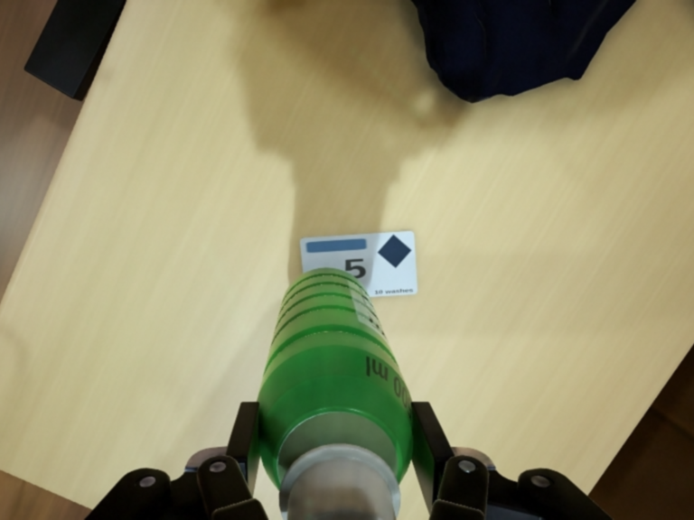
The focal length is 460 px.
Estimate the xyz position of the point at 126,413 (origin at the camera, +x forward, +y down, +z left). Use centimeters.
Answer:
(36.0, 12.3, 17.7)

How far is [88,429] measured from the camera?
36.0cm

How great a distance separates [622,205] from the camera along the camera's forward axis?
363 millimetres

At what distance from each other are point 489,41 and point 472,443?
30.4cm

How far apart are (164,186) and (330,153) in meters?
0.123

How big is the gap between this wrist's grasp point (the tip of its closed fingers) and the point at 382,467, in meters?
0.050

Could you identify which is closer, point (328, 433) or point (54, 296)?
point (328, 433)

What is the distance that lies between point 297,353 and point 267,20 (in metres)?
0.249

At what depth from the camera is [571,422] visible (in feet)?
1.288

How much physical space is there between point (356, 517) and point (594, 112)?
338mm

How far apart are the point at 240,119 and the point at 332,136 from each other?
6.6 cm

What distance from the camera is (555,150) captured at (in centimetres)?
35.1

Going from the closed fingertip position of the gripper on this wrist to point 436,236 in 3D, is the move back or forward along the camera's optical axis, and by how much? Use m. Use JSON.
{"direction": "forward", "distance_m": 0.173}

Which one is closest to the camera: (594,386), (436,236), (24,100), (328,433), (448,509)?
(448,509)

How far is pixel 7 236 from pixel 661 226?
2.942ft

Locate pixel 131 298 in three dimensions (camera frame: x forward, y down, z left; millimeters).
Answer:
(344, 29, 165)

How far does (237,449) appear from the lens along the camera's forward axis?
14.3 cm

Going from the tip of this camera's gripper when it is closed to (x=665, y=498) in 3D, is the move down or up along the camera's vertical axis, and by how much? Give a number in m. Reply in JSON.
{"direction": "down", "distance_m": 0.267}

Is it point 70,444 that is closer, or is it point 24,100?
point 70,444

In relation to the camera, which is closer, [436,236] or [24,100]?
[436,236]

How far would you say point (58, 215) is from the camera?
0.328 metres

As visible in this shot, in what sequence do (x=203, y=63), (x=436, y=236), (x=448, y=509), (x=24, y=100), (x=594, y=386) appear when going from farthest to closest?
(x=24, y=100) > (x=594, y=386) > (x=436, y=236) > (x=203, y=63) > (x=448, y=509)

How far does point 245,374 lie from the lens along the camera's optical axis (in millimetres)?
362

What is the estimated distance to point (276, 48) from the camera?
321 millimetres

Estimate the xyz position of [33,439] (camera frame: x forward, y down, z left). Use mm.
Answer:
(358, 145, 253)

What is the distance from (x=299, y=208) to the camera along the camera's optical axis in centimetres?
34.3

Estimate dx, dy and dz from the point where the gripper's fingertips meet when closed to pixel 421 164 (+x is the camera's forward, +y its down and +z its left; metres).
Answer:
(0.162, -0.132, -0.059)
